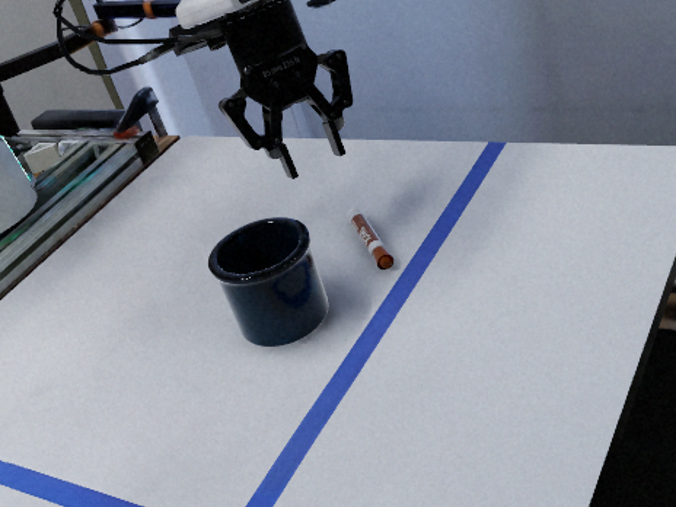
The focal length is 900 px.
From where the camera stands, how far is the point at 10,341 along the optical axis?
1032 millimetres

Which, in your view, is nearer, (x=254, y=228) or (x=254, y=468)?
(x=254, y=468)

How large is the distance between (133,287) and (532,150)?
1.650 feet

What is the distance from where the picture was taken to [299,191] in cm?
114.5

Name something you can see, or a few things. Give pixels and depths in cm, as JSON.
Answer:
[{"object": "dark blue mug", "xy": [274, 281], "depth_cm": 85.3}]

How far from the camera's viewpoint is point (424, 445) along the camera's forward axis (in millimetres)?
747

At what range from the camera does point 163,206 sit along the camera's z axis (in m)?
1.21

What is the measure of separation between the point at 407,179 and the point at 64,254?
455 millimetres

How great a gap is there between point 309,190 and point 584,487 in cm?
57.5

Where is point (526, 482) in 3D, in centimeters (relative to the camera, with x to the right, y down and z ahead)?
(14.4, 17.5, 69.1)

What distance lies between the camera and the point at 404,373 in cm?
82.3

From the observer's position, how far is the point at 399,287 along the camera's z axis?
929 mm

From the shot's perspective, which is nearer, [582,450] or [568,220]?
[582,450]

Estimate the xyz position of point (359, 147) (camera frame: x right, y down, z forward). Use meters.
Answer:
(0.028, -0.141, 1.200)

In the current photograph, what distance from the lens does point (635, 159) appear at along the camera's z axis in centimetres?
101.0

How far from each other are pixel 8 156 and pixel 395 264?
55.1 cm

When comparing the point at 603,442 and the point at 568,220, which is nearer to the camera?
the point at 603,442

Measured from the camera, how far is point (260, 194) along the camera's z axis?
1.17m
